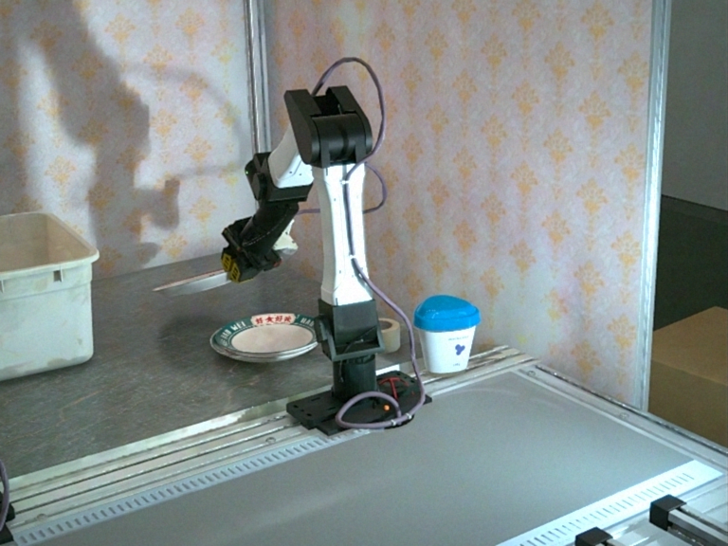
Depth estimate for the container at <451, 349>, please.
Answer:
1.74 metres
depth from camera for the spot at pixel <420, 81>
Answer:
1.93 metres
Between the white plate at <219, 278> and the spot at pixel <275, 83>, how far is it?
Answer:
0.53 metres
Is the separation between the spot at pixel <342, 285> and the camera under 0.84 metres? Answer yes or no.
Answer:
no
